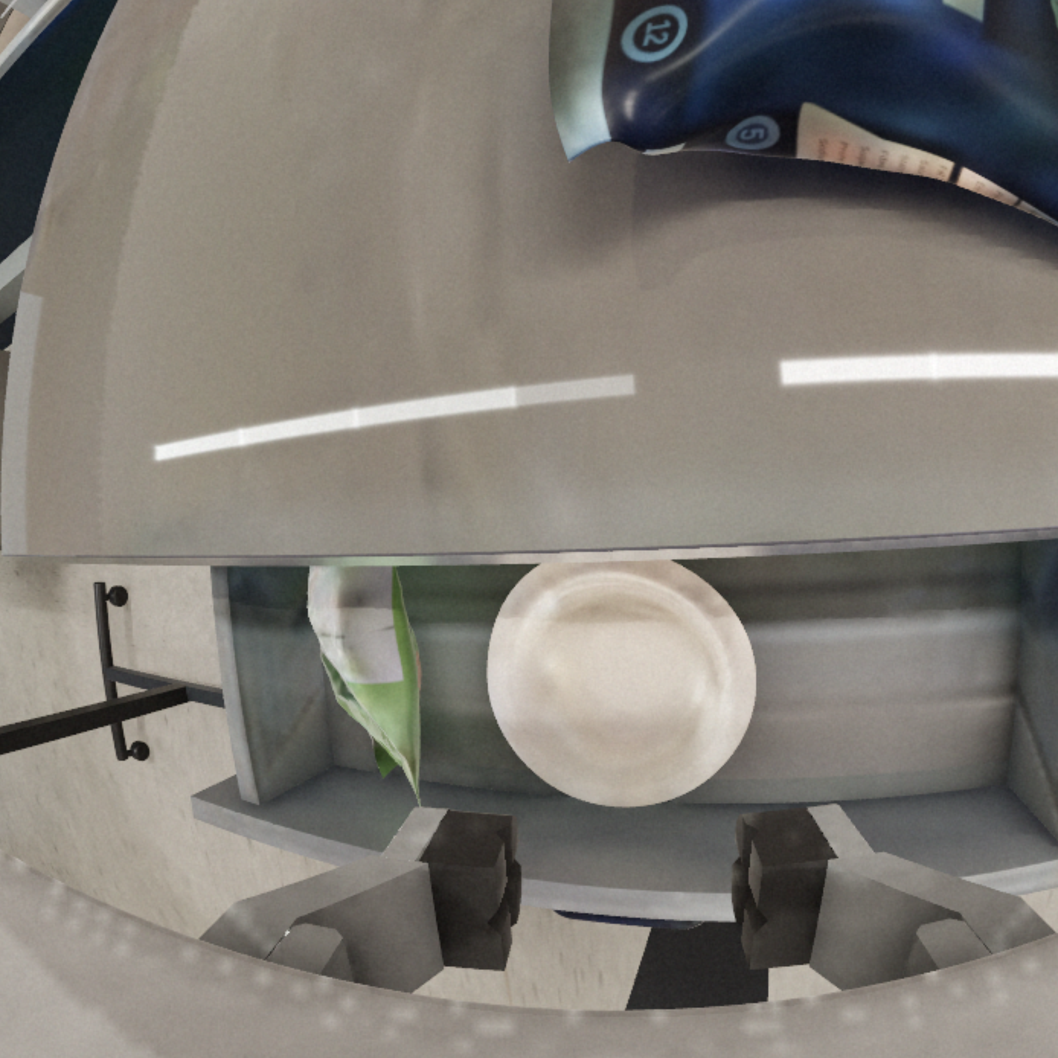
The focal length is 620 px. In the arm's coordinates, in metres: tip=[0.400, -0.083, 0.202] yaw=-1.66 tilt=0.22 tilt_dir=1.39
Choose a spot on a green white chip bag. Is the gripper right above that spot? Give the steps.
Green white chip bag: at (381, 641)
Where the gripper would land: (719, 611)
Offset right in the image ~ -0.182 m
Offset up in the image ~ -0.019 m
Image right, in the arm's axes = (cos(yaw), sin(yaw)) = (cos(-1.66), sin(-1.66)) = (-0.089, -0.996)
Image up, in the arm's axes = (-sin(yaw), cos(yaw)) = (0.996, -0.089)
Move = offset right * image right + offset up * image up = -0.182 * (-0.089, -0.996) + (-0.019) * (0.996, -0.089) = (-0.003, 0.183) m
Target = tip + move = (0.400, -0.083) + (-0.003, 0.183) = (0.397, 0.100) m
Length of the move = sqrt((-0.003)**2 + 0.183**2) = 0.183 m
Lined up (within 0.02 m)? 0.183 >= 0.02, so no
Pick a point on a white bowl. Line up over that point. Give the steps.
White bowl: at (605, 702)
Where the gripper would land: (719, 611)
Offset right in the image ~ -0.071 m
Offset up in the image ~ -0.066 m
Image right, in the arm's axes = (cos(yaw), sin(yaw)) = (cos(-1.66), sin(-1.66)) = (-0.089, -0.996)
Image up, in the arm's axes = (-sin(yaw), cos(yaw)) = (0.996, -0.089)
Move = offset right * image right + offset up * image up = -0.071 * (-0.089, -0.996) + (-0.066) * (0.996, -0.089) = (-0.059, 0.077) m
Target = tip + move = (0.400, -0.083) + (-0.059, 0.077) = (0.341, -0.006) m
Length of the move = sqrt((-0.059)**2 + 0.077**2) = 0.097 m
Lined up before the move (within 0.02 m)? 0.097 >= 0.02, so no
